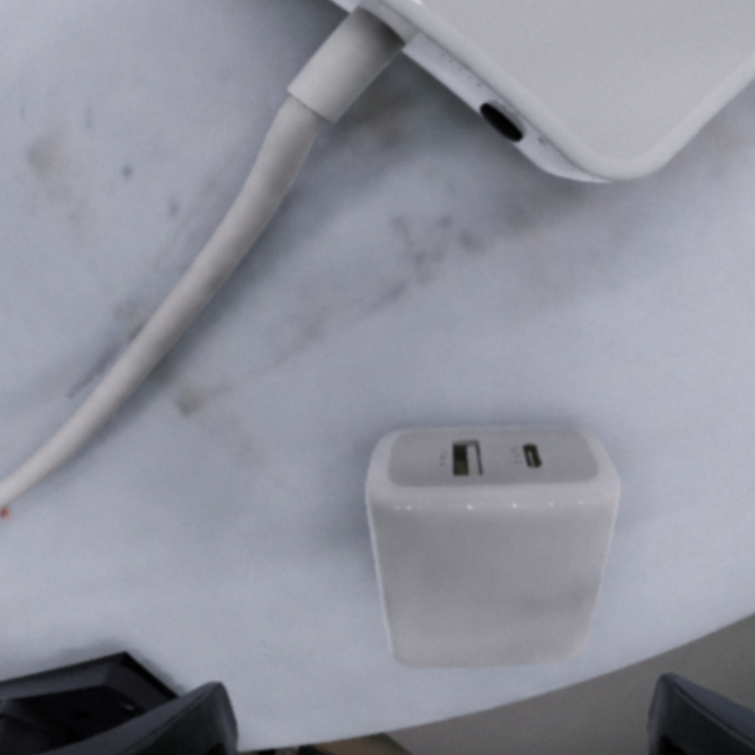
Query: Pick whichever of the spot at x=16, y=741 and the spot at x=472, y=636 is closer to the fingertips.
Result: The answer is the spot at x=472, y=636.
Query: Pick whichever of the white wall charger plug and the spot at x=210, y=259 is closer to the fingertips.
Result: The answer is the white wall charger plug.
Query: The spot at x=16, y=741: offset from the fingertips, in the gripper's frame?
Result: It's 18.0 cm to the left, 9.0 cm down and 4.0 cm forward in the gripper's frame.
